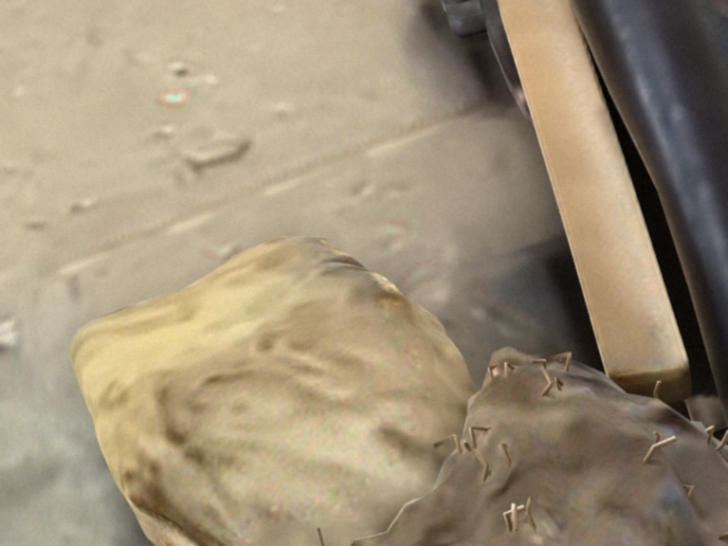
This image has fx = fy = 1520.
Calculate the distance from the surface at (566, 138) to the small tan wood offcut near (623, 334). [inches] -> around 1.9 inches
Quick one: depth of the surface at (304, 123), in inches? -> around 14.1 inches
How big is the depth gap between the surface at (401, 76) and the small tan wood offcut near (623, 334), in inches? -> around 3.2 inches
what is distance between the surface at (171, 324) and the surface at (81, 342)
[inches] -> around 0.8 inches
I'm trying to figure out if the surface at (329, 502) or the surface at (566, 138) is closer to the camera. Which? -> the surface at (329, 502)
